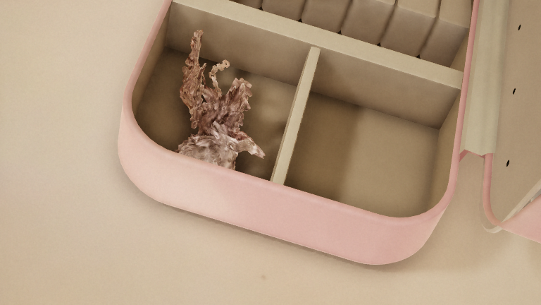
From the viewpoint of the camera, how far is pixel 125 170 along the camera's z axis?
28.1 centimetres

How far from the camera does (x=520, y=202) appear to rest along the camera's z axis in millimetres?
236

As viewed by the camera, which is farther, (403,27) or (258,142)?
(403,27)

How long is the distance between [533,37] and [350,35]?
0.268ft

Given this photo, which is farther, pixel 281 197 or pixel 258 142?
pixel 258 142

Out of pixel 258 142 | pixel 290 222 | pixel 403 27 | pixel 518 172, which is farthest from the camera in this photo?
pixel 403 27

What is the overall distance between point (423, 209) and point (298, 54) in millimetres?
69

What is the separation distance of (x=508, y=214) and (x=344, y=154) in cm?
7.5

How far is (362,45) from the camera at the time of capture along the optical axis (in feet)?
0.98

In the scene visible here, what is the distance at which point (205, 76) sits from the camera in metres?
0.31

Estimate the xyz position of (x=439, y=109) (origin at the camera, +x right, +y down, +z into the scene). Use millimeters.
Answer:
(60, -15, 307)

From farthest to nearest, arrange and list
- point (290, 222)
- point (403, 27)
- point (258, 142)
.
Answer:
1. point (403, 27)
2. point (258, 142)
3. point (290, 222)

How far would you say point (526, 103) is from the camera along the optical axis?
0.842ft

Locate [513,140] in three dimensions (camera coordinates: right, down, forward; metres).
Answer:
(0.073, -0.003, 0.258)

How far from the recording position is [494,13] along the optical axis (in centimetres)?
31.1

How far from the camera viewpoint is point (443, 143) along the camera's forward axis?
301mm

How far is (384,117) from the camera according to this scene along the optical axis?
0.32 meters

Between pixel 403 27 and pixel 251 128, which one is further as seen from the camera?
pixel 403 27

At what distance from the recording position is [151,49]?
0.28 m

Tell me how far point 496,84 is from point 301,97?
0.07 metres

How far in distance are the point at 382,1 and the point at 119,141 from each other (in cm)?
11.0

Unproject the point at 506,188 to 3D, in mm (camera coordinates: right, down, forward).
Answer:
(69, 11, 251)
